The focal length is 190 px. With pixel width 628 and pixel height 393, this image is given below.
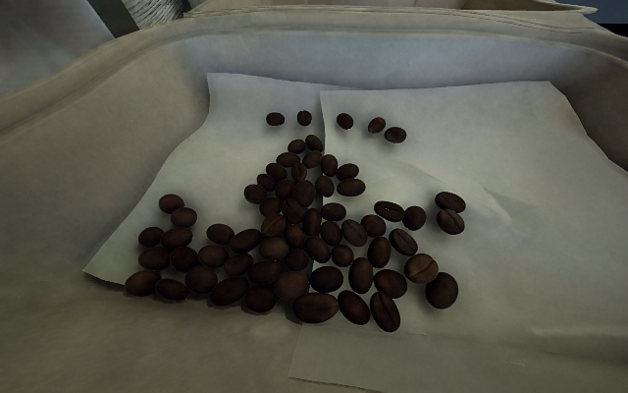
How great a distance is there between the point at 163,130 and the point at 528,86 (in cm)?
19.5

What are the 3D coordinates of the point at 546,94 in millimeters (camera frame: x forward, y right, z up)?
(97, 121, 53)

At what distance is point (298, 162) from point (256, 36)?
0.078 m

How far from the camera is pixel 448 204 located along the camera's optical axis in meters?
0.074

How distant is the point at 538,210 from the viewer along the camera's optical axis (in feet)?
0.244

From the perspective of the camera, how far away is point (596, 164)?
0.243 feet

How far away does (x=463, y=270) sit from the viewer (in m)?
0.068

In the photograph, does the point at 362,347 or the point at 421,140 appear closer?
the point at 362,347

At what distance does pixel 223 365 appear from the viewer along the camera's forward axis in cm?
3.9

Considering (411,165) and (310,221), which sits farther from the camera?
(411,165)

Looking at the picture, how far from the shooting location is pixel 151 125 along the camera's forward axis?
0.090 m

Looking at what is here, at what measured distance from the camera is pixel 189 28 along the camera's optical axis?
0.347 feet

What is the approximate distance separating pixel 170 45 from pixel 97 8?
39 millimetres

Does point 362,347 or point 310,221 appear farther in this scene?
point 310,221

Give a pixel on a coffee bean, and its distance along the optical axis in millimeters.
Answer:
(244, 246), 67 millimeters

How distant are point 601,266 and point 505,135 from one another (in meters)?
0.066

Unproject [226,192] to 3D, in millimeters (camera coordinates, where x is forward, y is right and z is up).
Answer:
(88, -42, 2)

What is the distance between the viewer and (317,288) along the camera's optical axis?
0.060m
